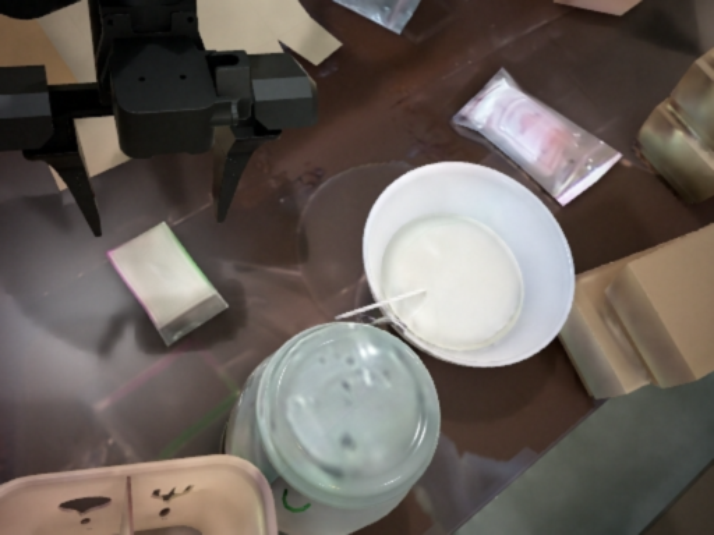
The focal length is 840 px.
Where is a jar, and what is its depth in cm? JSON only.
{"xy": [304, 407], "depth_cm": 39.3}
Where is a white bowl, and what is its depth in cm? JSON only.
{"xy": [516, 223], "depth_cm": 59.2}
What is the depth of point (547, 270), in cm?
57.8
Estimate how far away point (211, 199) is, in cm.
57.9
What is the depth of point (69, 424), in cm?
49.7
